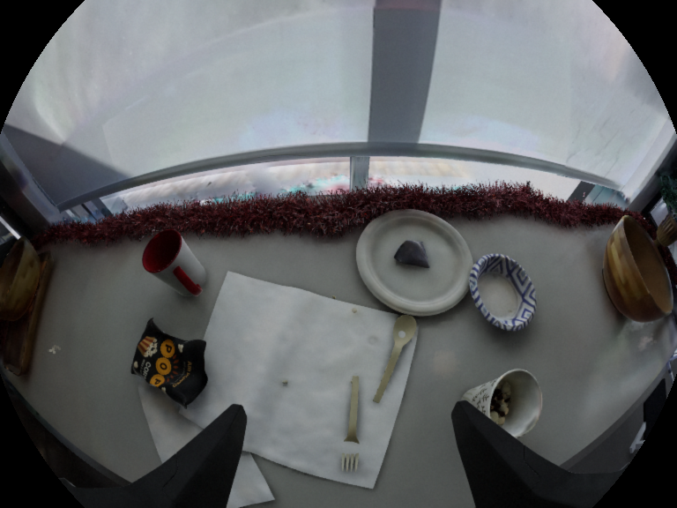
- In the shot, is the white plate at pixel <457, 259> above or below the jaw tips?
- above
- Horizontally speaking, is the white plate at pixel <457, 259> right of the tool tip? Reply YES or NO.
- YES
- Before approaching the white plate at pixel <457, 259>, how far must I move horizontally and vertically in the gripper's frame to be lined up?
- 0.224 meters right, then 0.051 meters down
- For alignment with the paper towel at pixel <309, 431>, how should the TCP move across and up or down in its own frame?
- 0.046 meters left, then 0.243 meters down
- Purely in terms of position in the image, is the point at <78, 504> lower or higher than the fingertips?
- lower
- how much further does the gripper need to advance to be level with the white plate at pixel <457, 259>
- 0.358 meters
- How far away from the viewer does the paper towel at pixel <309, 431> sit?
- 0.291 meters
